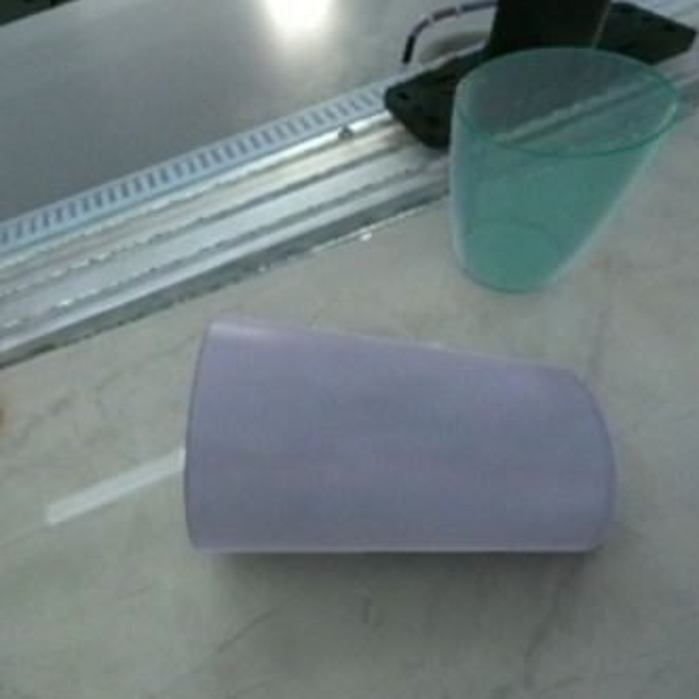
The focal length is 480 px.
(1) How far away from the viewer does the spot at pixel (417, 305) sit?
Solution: approx. 0.274 metres
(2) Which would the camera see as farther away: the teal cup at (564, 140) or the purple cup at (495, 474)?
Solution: the teal cup
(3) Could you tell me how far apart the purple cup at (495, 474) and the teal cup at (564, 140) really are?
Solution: approx. 0.177 metres
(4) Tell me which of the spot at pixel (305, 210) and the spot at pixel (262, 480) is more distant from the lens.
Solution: the spot at pixel (305, 210)
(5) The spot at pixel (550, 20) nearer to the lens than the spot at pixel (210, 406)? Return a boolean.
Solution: false
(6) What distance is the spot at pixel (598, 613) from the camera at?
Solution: approx. 0.209 metres
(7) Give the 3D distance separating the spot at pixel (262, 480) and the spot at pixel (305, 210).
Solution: approx. 0.212 metres
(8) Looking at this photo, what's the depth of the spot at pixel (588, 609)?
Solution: approx. 0.210 metres
